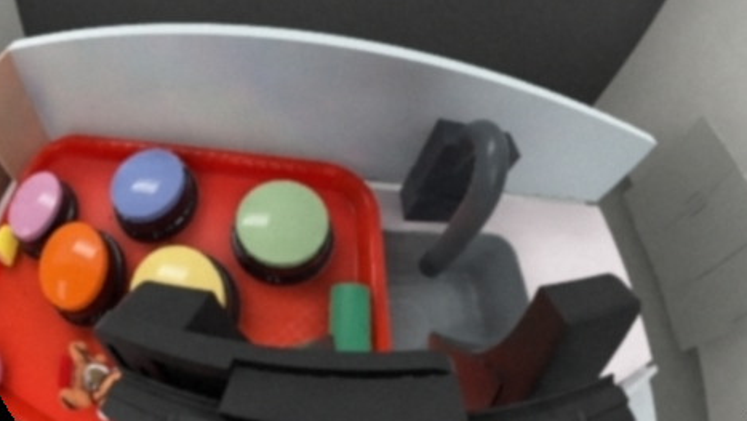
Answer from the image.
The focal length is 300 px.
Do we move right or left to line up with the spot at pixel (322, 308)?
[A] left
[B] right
[A] left
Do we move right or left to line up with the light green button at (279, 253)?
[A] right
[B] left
[B] left
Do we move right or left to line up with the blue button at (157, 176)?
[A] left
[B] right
[A] left
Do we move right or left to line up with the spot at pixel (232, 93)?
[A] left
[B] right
[A] left
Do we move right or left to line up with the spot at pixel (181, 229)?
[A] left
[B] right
[A] left
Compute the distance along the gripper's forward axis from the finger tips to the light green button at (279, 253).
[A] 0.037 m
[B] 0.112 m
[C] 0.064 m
[C] 0.064 m
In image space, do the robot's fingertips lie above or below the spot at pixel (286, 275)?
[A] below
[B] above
[A] below
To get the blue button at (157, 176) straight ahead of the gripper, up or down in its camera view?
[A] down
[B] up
[B] up
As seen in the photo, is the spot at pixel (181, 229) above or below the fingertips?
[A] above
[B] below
[A] above
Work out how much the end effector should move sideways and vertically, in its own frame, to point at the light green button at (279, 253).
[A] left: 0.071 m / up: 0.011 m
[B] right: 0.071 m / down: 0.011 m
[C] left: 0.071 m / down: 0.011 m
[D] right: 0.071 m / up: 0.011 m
[A] left: 0.071 m / up: 0.011 m
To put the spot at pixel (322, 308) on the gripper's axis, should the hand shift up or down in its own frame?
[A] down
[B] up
[A] down
